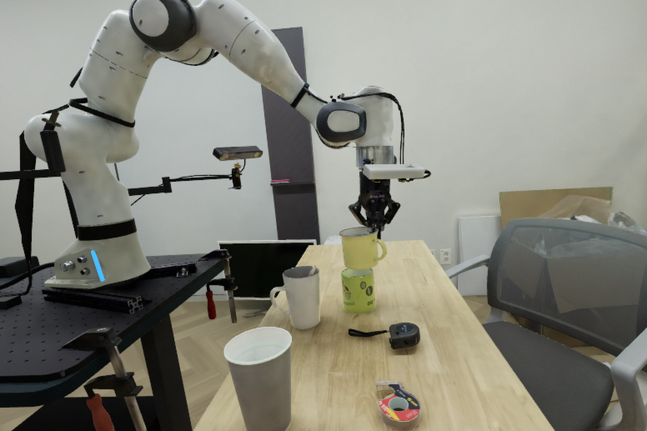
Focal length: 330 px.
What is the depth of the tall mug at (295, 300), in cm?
76.5
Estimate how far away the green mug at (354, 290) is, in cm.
80.6
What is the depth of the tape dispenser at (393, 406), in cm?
47.9
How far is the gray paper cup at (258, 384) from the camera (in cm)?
44.6
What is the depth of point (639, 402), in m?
0.650
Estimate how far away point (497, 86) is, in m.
2.187
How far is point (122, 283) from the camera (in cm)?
81.5
